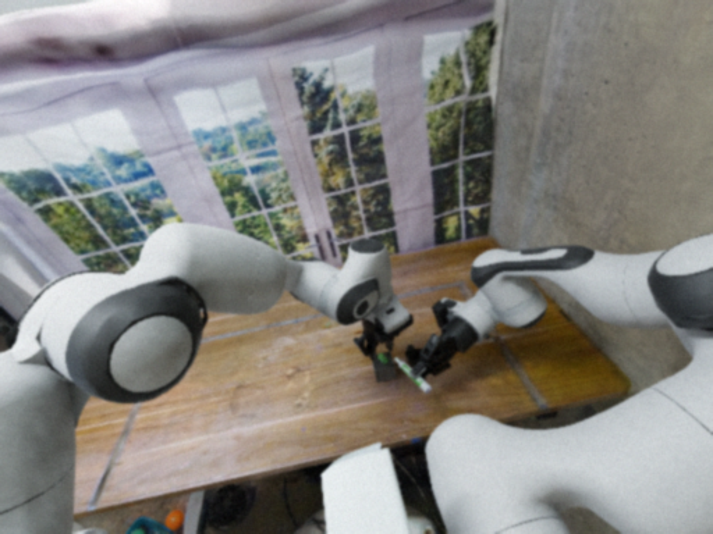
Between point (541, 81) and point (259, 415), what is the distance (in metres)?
1.173

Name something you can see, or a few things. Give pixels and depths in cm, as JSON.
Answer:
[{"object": "dark gray block", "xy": [386, 370], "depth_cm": 87.9}]

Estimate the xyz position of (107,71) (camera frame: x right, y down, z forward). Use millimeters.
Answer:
(-650, -512, 884)

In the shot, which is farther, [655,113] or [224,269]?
[655,113]

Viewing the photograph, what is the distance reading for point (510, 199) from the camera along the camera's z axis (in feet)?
3.913

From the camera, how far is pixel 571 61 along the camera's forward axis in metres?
0.810

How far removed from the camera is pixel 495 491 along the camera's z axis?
1.052ft

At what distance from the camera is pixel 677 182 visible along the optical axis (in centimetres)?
61.8

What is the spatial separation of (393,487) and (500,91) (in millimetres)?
1237

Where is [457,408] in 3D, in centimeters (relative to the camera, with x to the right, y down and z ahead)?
(24.3, 34.0, 81.4)

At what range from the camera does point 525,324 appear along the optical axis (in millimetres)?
701

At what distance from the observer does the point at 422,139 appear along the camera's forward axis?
1145 millimetres

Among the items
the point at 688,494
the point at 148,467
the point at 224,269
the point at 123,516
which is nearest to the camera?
the point at 688,494

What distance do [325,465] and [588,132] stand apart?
5.198ft

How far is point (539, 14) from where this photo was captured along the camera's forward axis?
886mm

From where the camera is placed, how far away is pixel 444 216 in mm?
1345

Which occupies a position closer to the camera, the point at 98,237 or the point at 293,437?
the point at 293,437

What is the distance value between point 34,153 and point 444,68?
1225 mm
